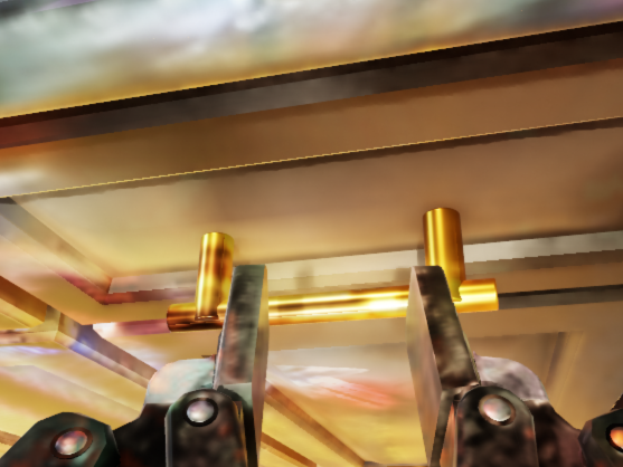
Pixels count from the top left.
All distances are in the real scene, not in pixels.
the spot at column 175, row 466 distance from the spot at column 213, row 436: 8 millimeters.
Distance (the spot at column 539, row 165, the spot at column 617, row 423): 111 millimeters.
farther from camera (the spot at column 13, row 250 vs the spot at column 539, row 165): The spot at column 13, row 250.
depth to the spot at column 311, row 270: 275 millimeters.
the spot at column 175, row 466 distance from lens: 96 millimeters.
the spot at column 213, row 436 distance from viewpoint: 101 millimeters.
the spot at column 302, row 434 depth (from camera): 579 millimeters.
